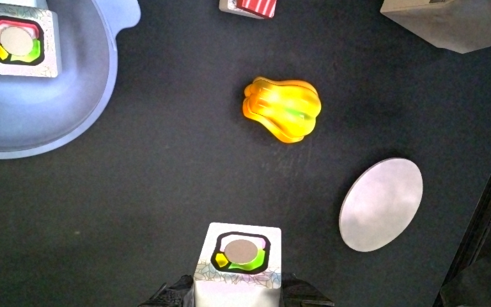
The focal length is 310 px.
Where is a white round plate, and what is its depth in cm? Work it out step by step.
Pixel: (372, 197)
Edge pixels: (343, 241), (417, 167)
Apparent size = √((417 - 343)² + (241 - 167)²) = 105 px
Actual size ≈ 12.1 cm
Depth = focal length × actual size / apparent size = 310 × 12.1 / 105 = 35.7 cm
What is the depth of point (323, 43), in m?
0.279
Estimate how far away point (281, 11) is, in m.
0.254
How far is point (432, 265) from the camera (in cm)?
48.1
